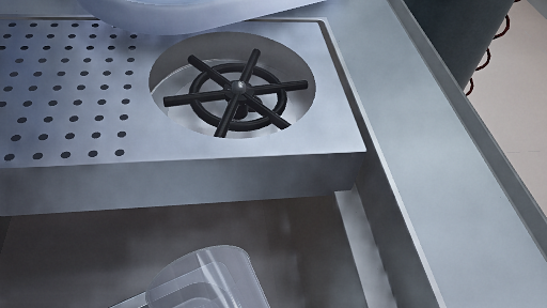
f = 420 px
Which one is deeper in the image, the spot at pixel (393, 257) or the cup rinser star at (234, 95)?

The cup rinser star at (234, 95).

Compute the norm of the vector from the cup rinser star at (234, 95) to the spot at pixel (157, 268). [cm] Roughly is fine.

20 cm.

If I'm looking through this camera, how far away is the spot at pixel (369, 2), in cm? Roughly is fine.

39 cm.

Tell me the distance between the camera and the spot at pixel (322, 172). [cm] Roughly is fine.

28 cm.

I need the actual distance from the spot at pixel (322, 172) to the spot at pixel (272, 50), not the on-screen one. [cm] Roughly is fine.

13 cm.

Depth ordering question: the spot at pixel (157, 268) in front of the spot at pixel (292, 135) relative to the camera? Reply YES or NO.

NO.

Estimate depth: the spot at pixel (272, 50). [cm] Roughly is fine.

36 cm.

Tell me the distance between the spot at pixel (369, 2) and the spot at pixel (393, 257). [cm] Roughly is fine.

25 cm.

